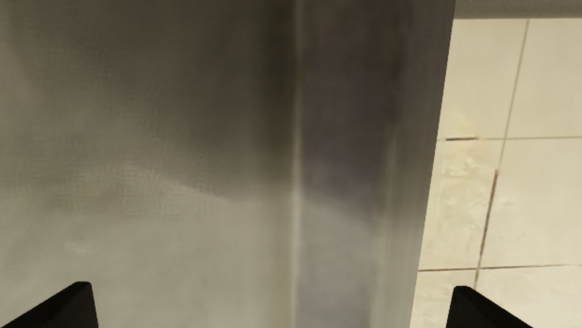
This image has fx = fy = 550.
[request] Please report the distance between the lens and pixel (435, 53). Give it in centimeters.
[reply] Close to 11.8cm.
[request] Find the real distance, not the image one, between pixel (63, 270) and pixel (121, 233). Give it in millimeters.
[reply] Roughly 22mm in a straight line.
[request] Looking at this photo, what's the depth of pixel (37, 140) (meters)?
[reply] Estimated at 0.140m.
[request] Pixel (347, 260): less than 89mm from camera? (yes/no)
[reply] no
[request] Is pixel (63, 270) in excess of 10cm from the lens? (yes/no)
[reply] yes
